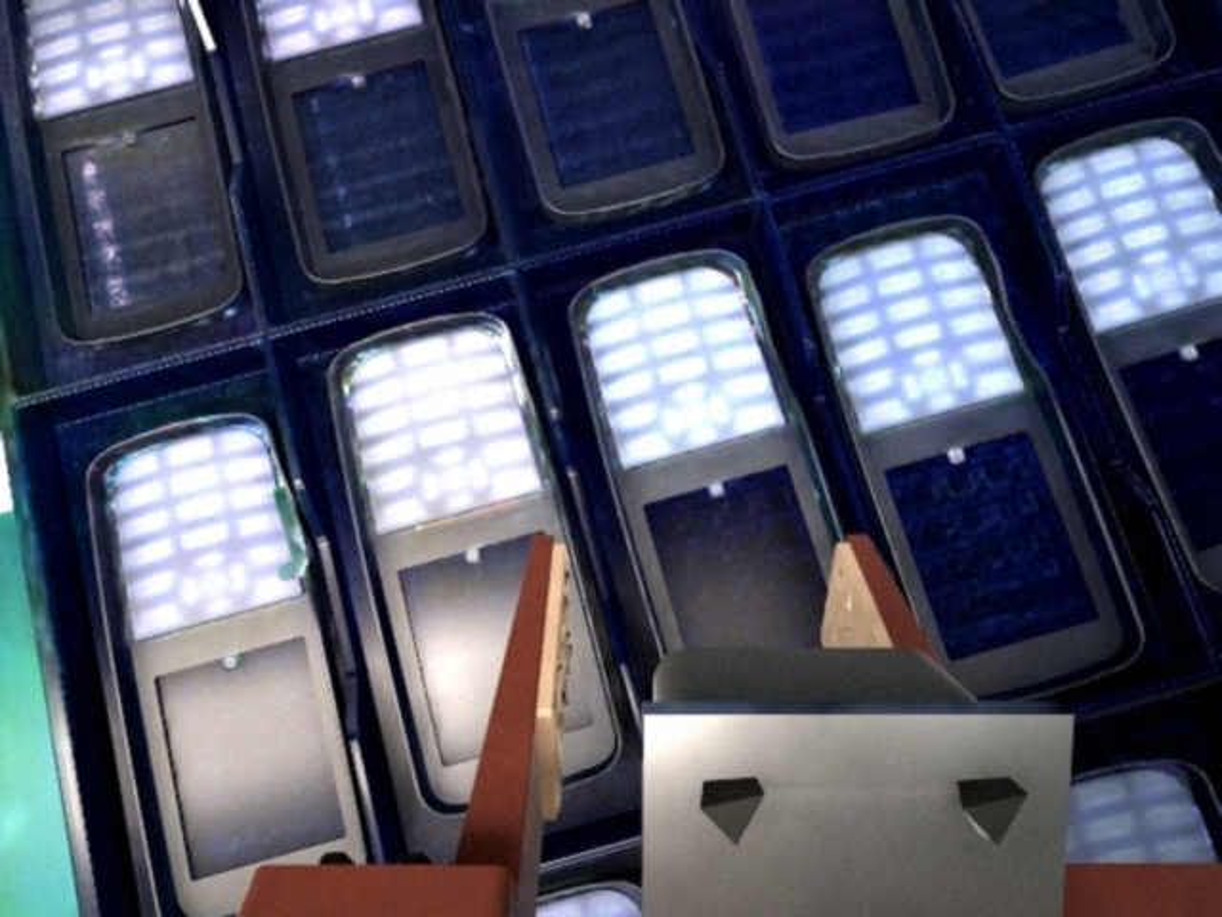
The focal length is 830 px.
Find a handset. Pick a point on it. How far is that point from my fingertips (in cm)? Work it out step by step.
Where the fingertips would meet: pixel (697, 591), depth: about 14.8 cm
Handset: pixel (119, 65), depth: about 23.2 cm
Forward = object depth - fingertip depth = 23.2 - 14.8 = 8.4 cm
Right of the fingertips: about -15.4 cm
Down from the fingertips: about -13.4 cm
Distance = sqrt(forward^2 + right^2 + down^2) = sqrt(8.4^2 + (-15.4)^2 + (-13.4)^2) = 22.1 cm
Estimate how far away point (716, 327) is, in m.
0.217
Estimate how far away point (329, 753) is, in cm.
20.3
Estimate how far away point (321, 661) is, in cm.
20.7
